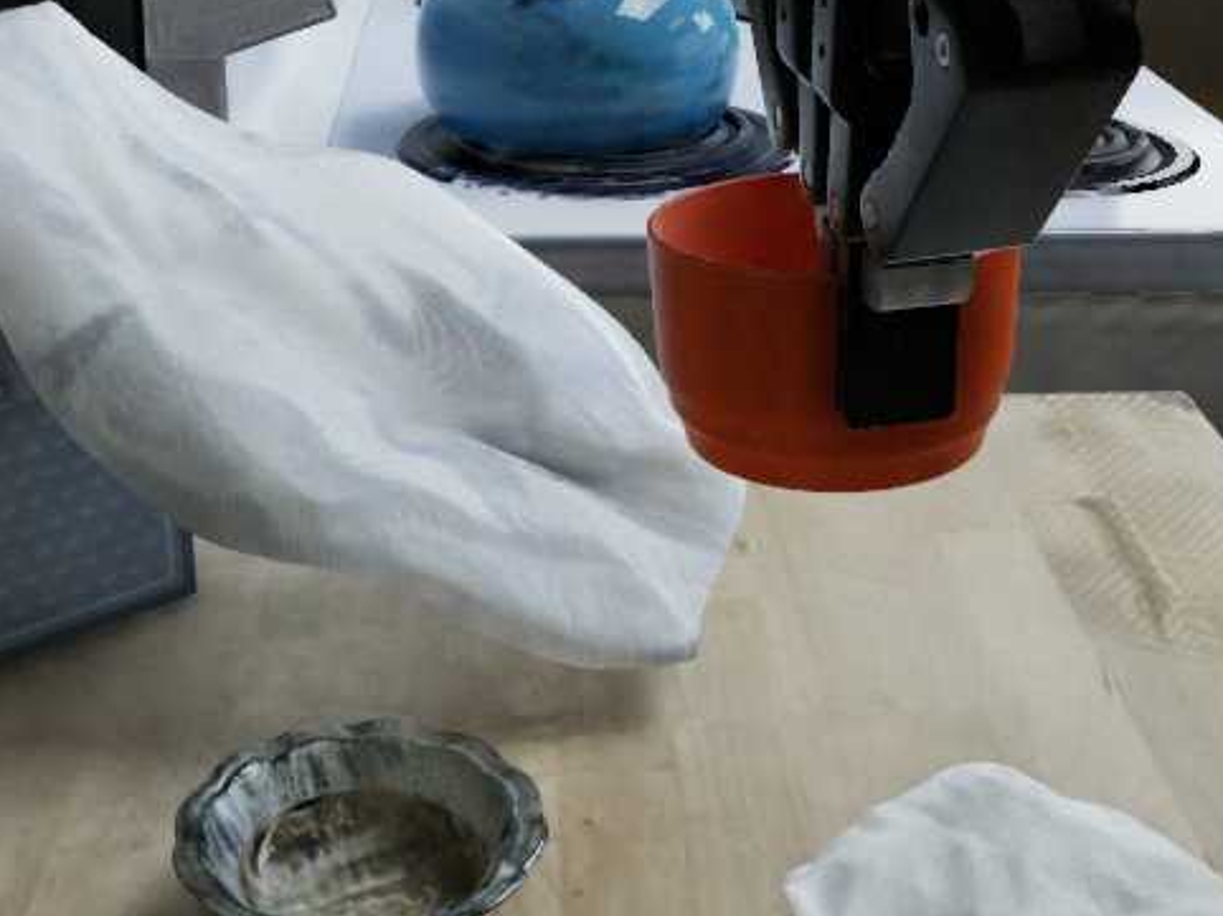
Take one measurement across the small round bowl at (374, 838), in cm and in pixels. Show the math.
Real span ≈ 8.9 cm
Edge pixels: (175, 838), (547, 838)
Span in the image = 547 - 175 = 372 px
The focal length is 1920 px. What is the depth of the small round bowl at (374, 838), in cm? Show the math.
Depth = focal length * real span / span in the image = 1920 * 8.9 / 372 = 45.9 cm
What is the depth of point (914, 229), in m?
0.306
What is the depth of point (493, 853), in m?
0.467
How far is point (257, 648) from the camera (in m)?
0.599
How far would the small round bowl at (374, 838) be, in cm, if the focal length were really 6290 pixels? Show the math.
Depth = focal length * real span / span in the image = 6290 * 8.9 / 372 = 150.5 cm
